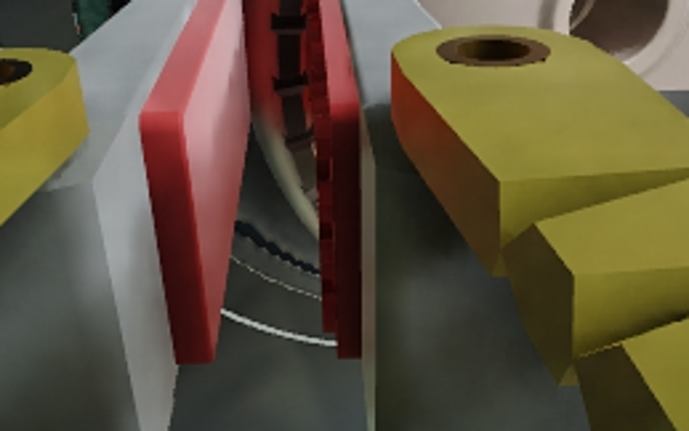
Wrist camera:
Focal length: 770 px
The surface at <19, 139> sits 0.04 m from the camera.
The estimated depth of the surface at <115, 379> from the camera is 0.05 m.
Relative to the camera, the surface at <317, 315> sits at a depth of 0.18 m.
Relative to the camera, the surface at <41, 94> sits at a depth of 0.04 m.
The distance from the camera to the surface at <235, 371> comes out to 0.18 m.
